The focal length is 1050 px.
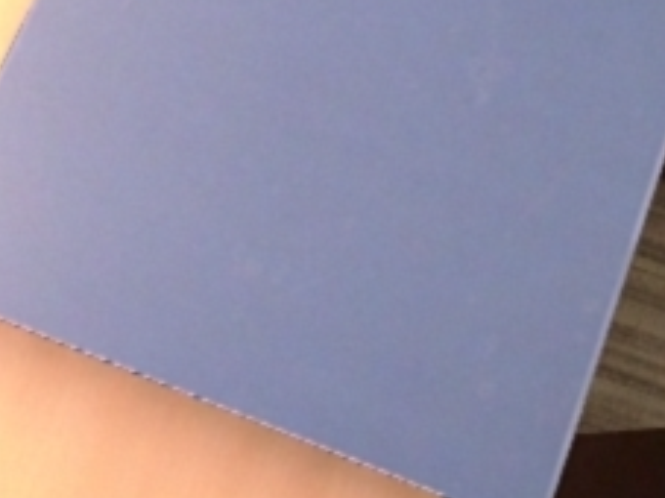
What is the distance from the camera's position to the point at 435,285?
368 millimetres

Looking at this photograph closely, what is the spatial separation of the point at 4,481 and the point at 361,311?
0.145 meters

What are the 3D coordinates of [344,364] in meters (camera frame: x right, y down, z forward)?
(0.004, 0.040, 0.361)

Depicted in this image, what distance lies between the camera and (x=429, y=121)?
0.380m

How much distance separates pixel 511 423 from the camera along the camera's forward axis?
360 mm

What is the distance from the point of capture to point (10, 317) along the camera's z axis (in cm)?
35.6

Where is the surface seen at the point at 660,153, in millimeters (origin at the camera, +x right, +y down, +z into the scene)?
(119, -35, 384)

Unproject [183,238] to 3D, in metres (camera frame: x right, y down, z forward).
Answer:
(-0.052, -0.004, 0.366)

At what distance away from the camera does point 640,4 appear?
395 millimetres

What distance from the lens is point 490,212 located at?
375 mm

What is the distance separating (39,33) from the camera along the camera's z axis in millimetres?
377

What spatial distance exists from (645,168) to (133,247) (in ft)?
0.609

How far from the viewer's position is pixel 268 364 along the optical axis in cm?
35.9

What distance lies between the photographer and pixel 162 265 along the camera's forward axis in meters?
0.363
